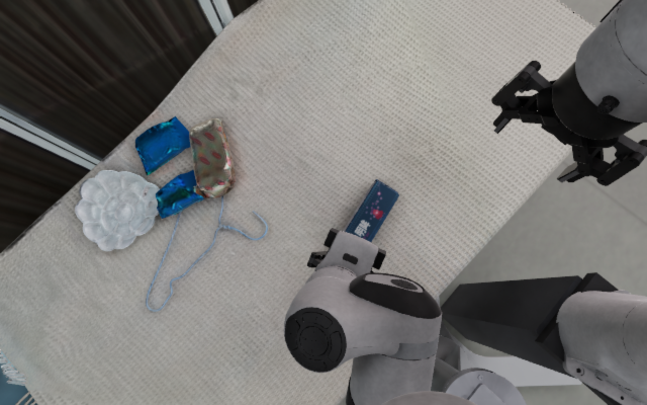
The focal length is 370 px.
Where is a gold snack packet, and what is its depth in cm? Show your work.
Position in the image: (217, 182)
Edges: (209, 119), (215, 198)
Span in the image = √((215 - 209)² + (198 - 119)²) = 79 px
True span ≈ 16.9 cm
Distance = focal length · true span / span in the image = 370 · 16.9 / 79 = 79.2 cm
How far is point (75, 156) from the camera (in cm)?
121.0
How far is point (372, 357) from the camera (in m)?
0.415
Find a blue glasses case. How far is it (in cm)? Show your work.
Position in the image: (374, 205)
Edges: (359, 204), (384, 219)
Span in the image = √((384 - 359)² + (219 - 204)²) = 29 px
True span ≈ 5.6 cm
Distance = focal length · true span / span in the image = 370 · 5.6 / 29 = 71.4 cm
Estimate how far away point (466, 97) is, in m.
0.815
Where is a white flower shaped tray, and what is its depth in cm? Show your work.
Position in the image: (116, 210)
Edges: (75, 209), (158, 212)
Span in the image = √((158 - 75)² + (212 - 209)²) = 83 px
True span ≈ 17.5 cm
Distance = focal length · true span / span in the image = 370 · 17.5 / 83 = 78.0 cm
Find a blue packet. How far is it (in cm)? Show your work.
Position in the image: (164, 148)
Edges: (140, 157), (185, 127)
Span in the image = √((185 - 140)² + (157 - 127)²) = 54 px
True span ≈ 11.5 cm
Distance = focal length · true span / span in the image = 370 · 11.5 / 54 = 78.8 cm
